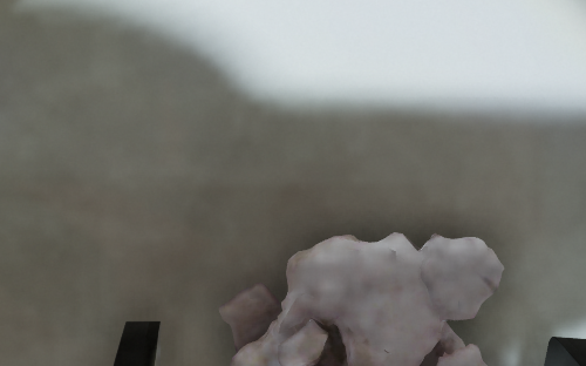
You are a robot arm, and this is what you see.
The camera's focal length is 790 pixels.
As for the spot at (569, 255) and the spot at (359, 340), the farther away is the spot at (569, 255).
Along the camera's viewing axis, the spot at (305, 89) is 0.160 metres out.
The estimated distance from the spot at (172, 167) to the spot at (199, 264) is 0.022 metres.
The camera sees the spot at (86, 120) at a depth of 0.156 metres.
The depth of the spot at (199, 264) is 0.167 metres.
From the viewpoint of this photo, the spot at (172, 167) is 0.160 metres away.
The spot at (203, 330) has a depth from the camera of 0.171 metres.
